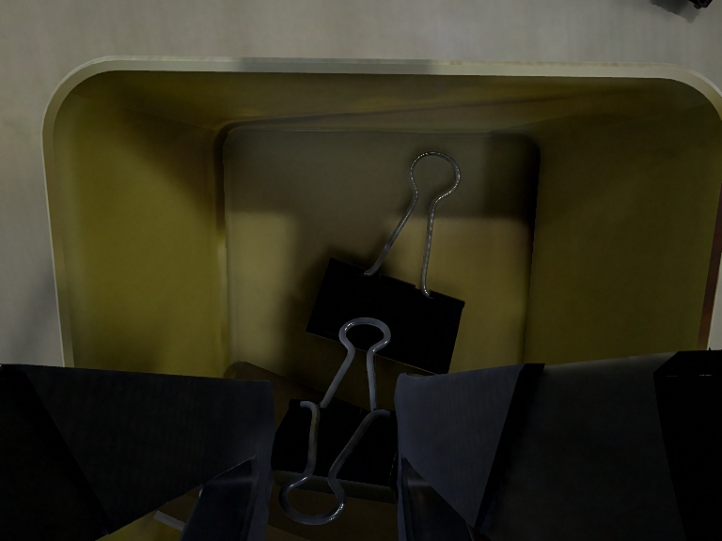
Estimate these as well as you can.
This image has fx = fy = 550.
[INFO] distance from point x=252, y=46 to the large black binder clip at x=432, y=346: 12.2 cm
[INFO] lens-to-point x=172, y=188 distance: 15.2 cm
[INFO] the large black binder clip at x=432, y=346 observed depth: 19.0 cm
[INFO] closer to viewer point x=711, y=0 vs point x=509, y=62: point x=509, y=62
